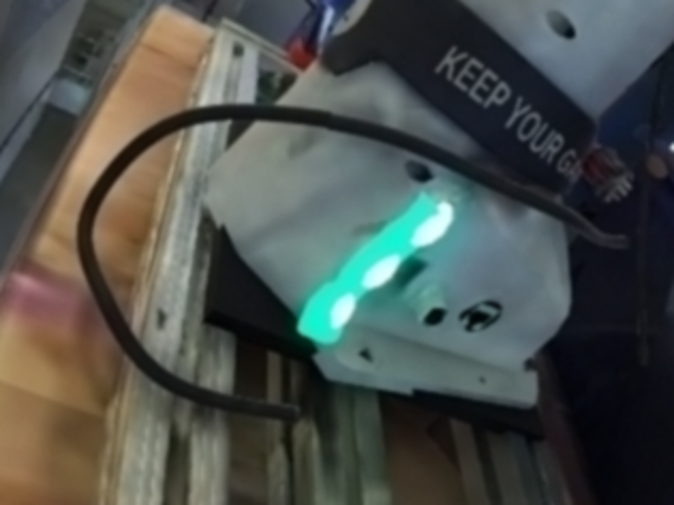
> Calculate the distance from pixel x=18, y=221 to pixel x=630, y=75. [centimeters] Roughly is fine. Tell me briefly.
Looks like 134 centimeters.
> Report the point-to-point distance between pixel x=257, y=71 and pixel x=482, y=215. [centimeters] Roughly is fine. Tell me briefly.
Somewhere around 26 centimeters.
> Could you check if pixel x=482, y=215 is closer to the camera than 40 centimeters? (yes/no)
Yes.
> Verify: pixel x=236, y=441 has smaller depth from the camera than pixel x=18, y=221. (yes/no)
Yes.
